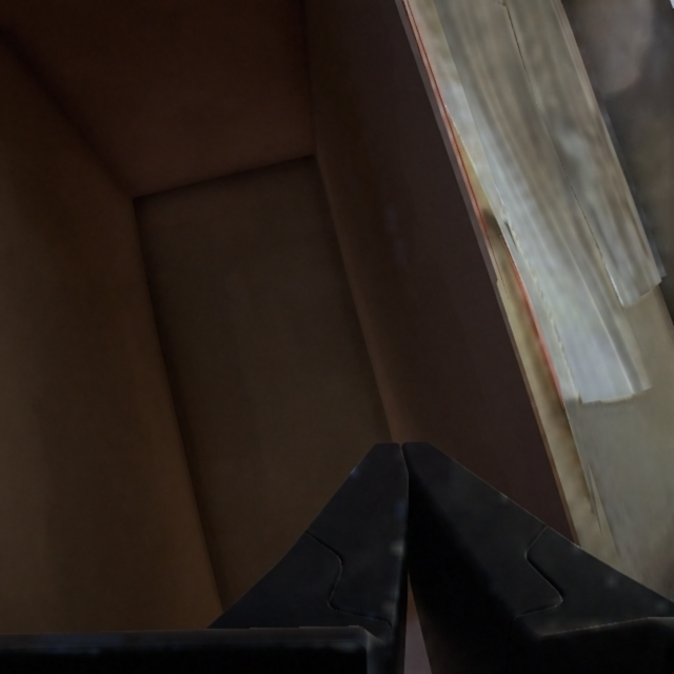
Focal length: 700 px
whats closer to the camera the surface at 204,435 or the surface at 475,509
Use a full sentence.
Out of the surface at 204,435 and the surface at 475,509, closest to the camera is the surface at 475,509.
Identify whichever of the surface at 603,590 and the surface at 484,275 lies farther from the camera. Use a full sentence.
Of the surface at 603,590 and the surface at 484,275, the one sitting further away is the surface at 484,275.
Can you tell me which is farther away, the surface at 92,152 or the surface at 411,488? Use a full sentence.
Between the surface at 92,152 and the surface at 411,488, the one lying at greater depth is the surface at 92,152.
Estimate how far from the lens the surface at 400,106 is. [cm] Use a full sentence.
The picture puts the surface at 400,106 at a depth of 14.1 centimetres.
